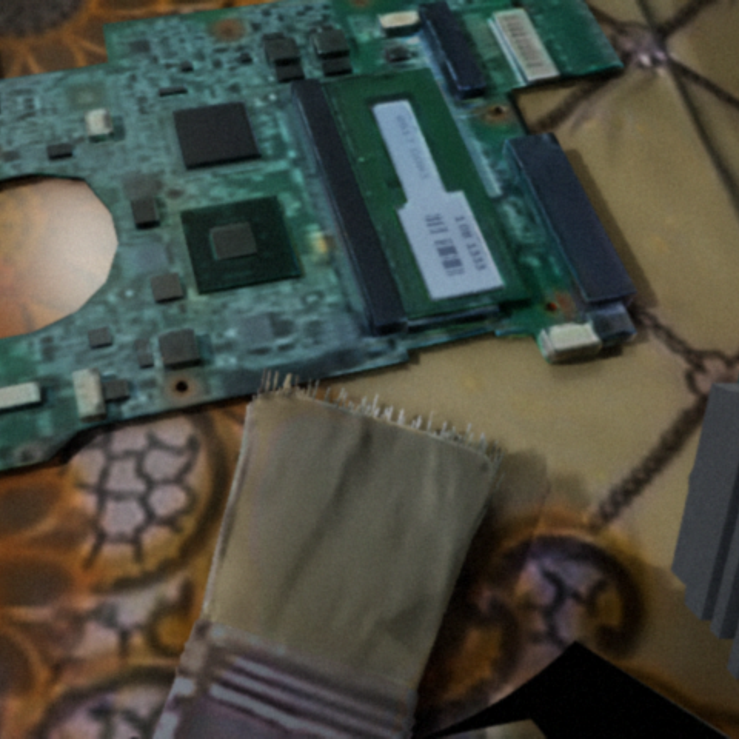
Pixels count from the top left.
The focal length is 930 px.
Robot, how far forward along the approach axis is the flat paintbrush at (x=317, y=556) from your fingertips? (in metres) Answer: 0.045
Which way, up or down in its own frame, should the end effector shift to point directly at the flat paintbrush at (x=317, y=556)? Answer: down
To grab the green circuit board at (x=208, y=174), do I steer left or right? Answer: left
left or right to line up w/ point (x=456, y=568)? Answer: right
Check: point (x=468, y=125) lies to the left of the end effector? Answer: no
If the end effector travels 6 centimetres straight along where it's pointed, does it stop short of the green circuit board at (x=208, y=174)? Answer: yes
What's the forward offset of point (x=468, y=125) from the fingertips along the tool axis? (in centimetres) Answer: 14.5
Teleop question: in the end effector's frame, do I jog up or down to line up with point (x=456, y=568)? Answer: down
